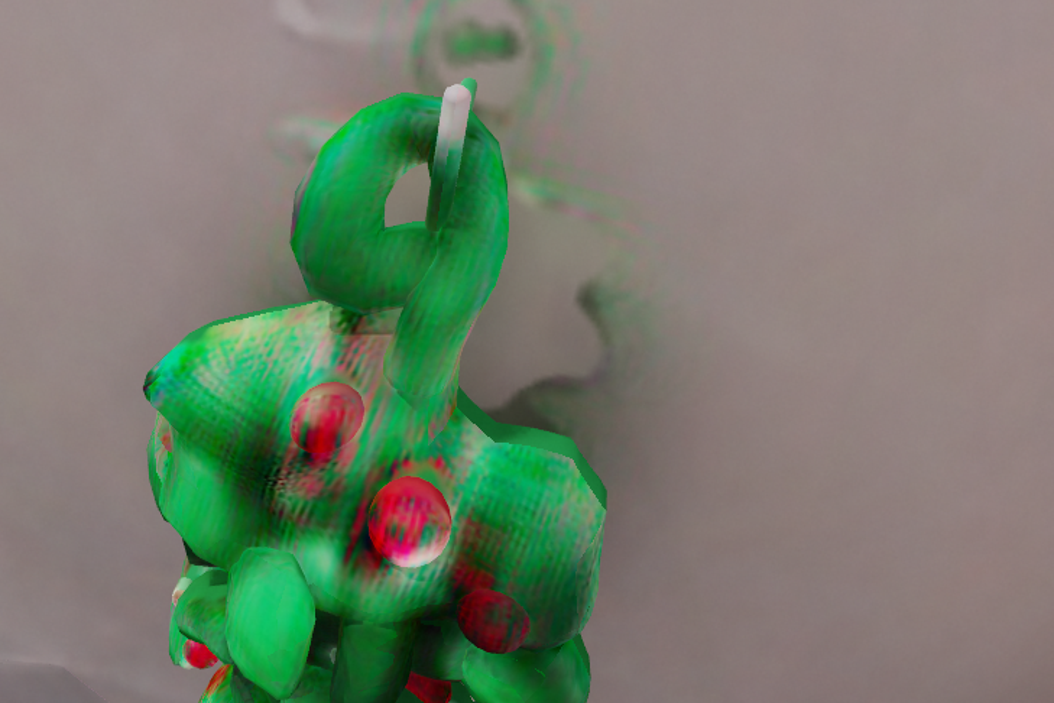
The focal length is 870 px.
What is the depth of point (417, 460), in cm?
12.3
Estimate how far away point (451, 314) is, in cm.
11.7
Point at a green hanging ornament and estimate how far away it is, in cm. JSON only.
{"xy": [333, 404], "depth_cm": 11.7}
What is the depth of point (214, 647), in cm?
14.7
